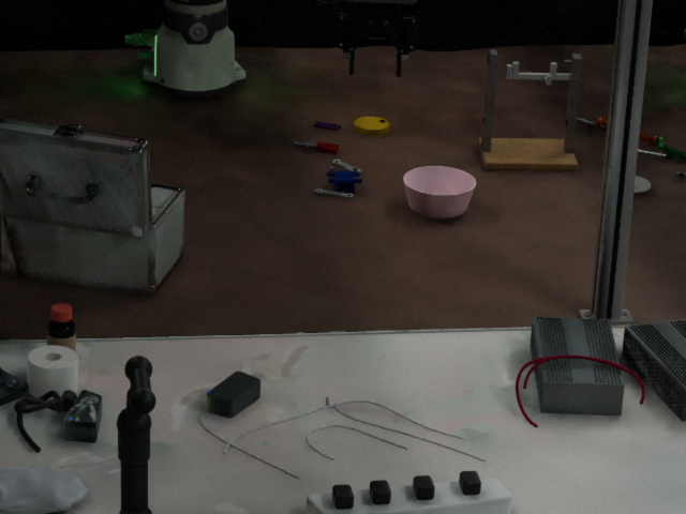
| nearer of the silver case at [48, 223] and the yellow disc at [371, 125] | the silver case |
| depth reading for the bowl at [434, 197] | 4.09 metres |
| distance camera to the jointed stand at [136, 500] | 3.13 metres |
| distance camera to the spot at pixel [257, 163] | 4.30 metres |
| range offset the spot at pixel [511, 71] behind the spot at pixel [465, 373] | 0.65 metres |
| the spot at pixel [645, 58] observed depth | 3.63 metres |
